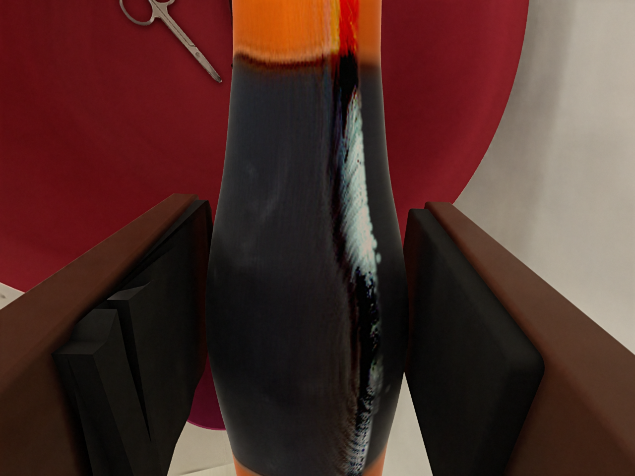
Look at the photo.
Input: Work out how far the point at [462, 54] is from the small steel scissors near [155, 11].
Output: I get 21.9 cm.
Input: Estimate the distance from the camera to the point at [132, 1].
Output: Close to 25.2 cm.
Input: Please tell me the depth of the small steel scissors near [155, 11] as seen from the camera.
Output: 25.5 cm or so.
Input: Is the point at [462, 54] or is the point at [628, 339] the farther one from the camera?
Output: The point at [462, 54], I'd say.
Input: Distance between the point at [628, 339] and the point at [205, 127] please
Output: 31.9 cm or so.
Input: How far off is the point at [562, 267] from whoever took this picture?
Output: I'd say 24.0 cm.
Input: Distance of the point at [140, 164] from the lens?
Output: About 27.2 cm.
